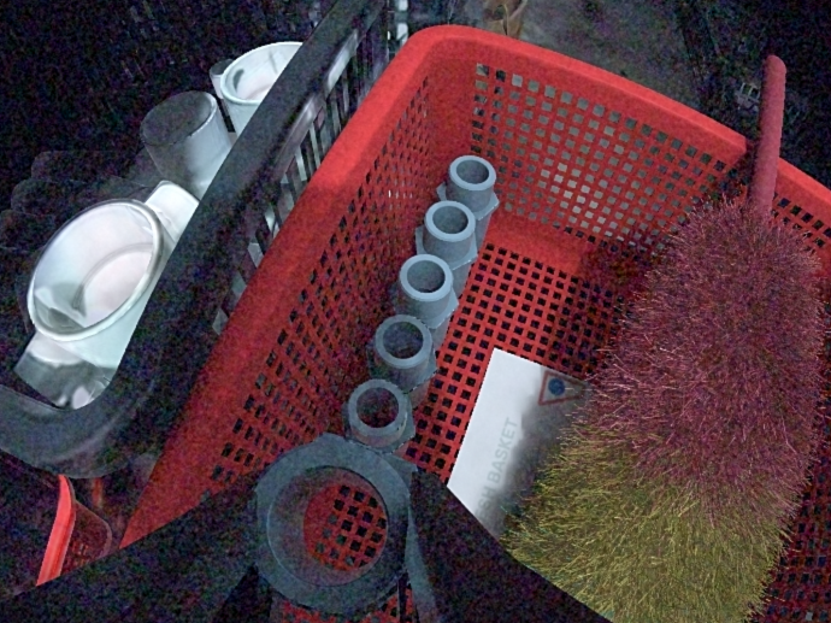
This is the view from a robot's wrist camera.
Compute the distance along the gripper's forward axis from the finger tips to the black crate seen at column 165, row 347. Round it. 0.05 meters
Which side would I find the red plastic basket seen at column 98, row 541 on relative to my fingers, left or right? Left
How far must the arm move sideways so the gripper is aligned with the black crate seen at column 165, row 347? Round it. Left by 0.05 meters
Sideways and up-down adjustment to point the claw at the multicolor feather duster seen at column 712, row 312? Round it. Right by 0.13 meters / up by 0.01 meters
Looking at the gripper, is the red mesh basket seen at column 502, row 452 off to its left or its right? Right
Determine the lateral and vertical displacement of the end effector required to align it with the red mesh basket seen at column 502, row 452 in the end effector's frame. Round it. Right by 0.07 meters / down by 0.09 meters
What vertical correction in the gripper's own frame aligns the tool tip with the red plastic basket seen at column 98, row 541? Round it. Down by 0.19 meters
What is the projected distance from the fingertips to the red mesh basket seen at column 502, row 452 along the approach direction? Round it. 0.15 meters
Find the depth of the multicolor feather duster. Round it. 0.16 meters
